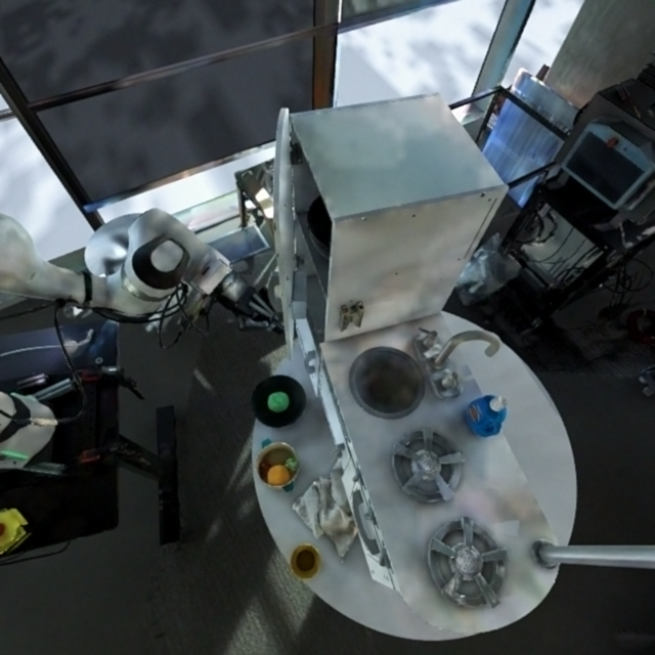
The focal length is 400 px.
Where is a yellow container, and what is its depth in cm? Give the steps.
Pixel: (303, 563)
Edge pixels: (289, 561), (320, 561)
Size in pixels = 320 - 289 = 31 px
Physical size ~ 7.9 cm
Distance from the camera = focal length * physical size / size in pixels = 400 * 7.9 / 31 = 101.9 cm
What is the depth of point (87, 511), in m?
0.982
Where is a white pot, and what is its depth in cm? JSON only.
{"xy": [284, 454], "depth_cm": 120.5}
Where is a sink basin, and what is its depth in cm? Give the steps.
Pixel: (394, 378)
Edge pixels: (349, 382), (424, 382)
Size in pixels = 424 - 349 = 75 px
Physical size ~ 16.3 cm
Distance from the camera = focal length * physical size / size in pixels = 400 * 16.3 / 75 = 86.9 cm
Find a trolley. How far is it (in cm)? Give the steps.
Pixel: (593, 194)
Edge pixels: (532, 324), (640, 131)
Size in pixels = sqrt((640 - 532)**2 + (324 - 131)**2) = 221 px
Physical size ~ 107.8 cm
Distance from the camera = focal length * physical size / size in pixels = 400 * 107.8 / 221 = 195.1 cm
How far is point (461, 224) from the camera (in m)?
0.658
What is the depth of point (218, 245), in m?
2.506
